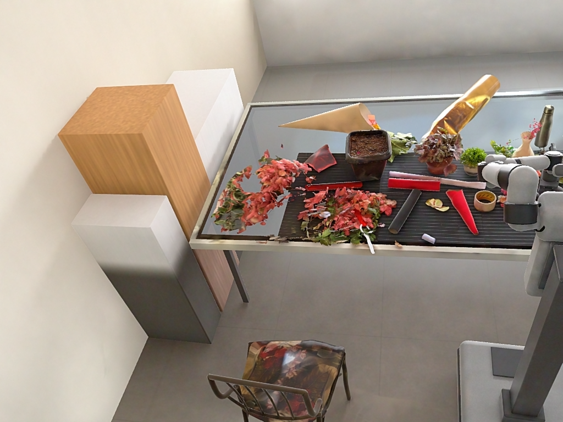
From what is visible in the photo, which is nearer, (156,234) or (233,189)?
(156,234)

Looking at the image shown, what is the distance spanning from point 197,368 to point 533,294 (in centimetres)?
183.2

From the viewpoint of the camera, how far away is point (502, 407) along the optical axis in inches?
82.52

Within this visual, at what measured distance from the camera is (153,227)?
2.199 metres

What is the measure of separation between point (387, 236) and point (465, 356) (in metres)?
0.760

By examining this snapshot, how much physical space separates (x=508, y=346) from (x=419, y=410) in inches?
20.90

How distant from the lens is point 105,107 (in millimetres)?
2270

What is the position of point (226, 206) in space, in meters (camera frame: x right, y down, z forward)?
(-0.264, -0.023, 2.367)

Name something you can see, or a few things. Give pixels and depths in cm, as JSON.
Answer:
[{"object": "metal chair", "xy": [266, 380], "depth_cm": 212.7}, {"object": "potted begonia", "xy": [447, 149], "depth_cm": 228.5}, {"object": "black planter", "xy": [359, 149], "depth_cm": 233.5}, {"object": "brown paper cone", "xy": [342, 120], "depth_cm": 260.6}]

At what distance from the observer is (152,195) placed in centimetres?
232.5

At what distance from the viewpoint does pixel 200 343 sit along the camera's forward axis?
289.1cm

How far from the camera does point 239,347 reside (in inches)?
111.31

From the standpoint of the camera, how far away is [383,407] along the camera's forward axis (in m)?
2.448

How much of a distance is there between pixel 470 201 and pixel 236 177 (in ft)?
3.681

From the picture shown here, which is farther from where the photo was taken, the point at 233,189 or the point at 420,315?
the point at 420,315

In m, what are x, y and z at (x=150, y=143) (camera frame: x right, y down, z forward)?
(-0.570, -0.293, 2.134)

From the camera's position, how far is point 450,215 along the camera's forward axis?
215.6cm
